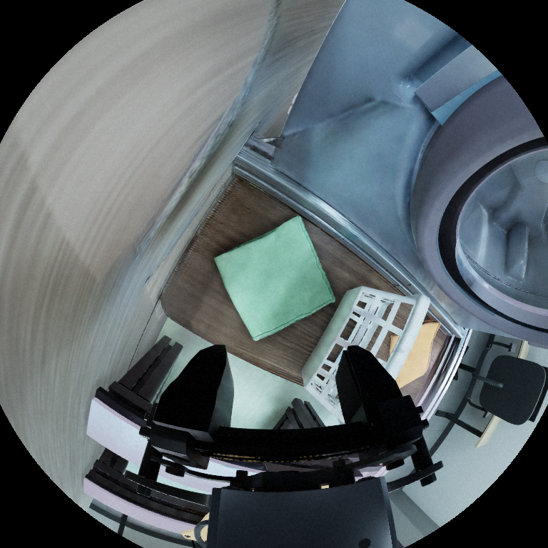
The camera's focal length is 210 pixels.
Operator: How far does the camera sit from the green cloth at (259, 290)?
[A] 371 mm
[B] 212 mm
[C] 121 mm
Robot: [B]
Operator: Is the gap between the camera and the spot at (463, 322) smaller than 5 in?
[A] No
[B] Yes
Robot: [A]
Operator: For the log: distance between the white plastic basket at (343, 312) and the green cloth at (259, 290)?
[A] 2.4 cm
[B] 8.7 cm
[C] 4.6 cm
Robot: [B]
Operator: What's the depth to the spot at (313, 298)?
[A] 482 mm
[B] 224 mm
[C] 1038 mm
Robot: [B]
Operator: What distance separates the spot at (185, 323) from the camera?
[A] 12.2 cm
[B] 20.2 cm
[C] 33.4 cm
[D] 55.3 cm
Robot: [B]
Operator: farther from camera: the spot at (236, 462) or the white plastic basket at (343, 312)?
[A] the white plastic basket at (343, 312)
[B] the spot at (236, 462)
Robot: [A]
